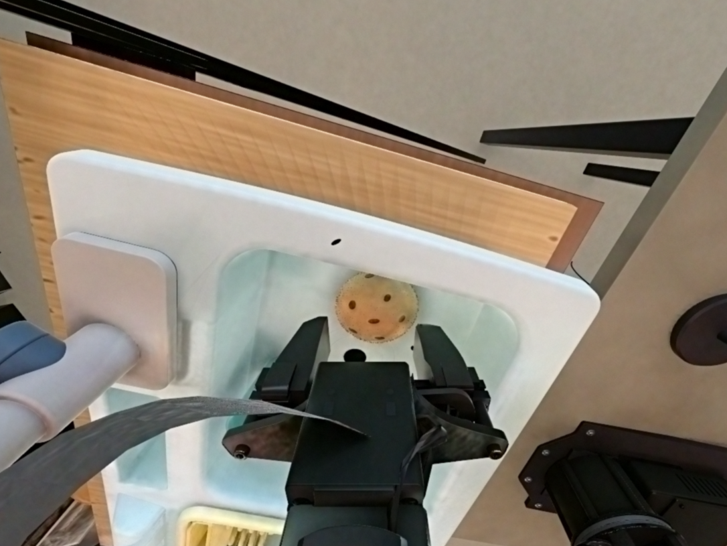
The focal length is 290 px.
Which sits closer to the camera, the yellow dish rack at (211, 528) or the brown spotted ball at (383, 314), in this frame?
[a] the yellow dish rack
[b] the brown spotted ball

[b] the brown spotted ball

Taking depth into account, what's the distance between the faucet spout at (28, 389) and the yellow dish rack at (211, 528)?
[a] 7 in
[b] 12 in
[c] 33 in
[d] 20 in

[a] 7 in

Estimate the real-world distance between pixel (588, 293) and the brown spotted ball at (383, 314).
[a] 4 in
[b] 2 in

[a] 4 in

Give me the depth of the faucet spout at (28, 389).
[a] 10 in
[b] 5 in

[b] 5 in

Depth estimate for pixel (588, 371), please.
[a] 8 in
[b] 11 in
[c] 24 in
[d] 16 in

[b] 11 in

